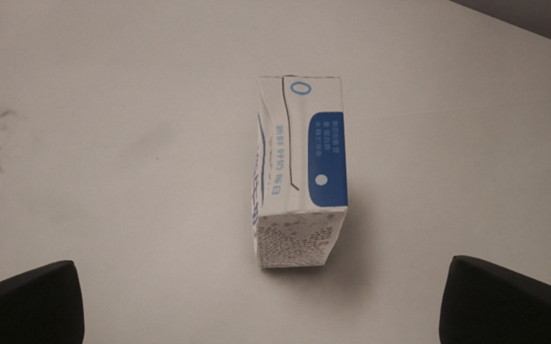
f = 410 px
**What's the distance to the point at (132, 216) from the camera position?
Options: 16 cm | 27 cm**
27 cm

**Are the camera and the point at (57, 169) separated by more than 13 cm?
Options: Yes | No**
Yes

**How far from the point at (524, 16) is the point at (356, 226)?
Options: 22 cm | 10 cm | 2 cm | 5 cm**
22 cm

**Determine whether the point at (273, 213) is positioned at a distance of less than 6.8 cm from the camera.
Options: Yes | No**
No

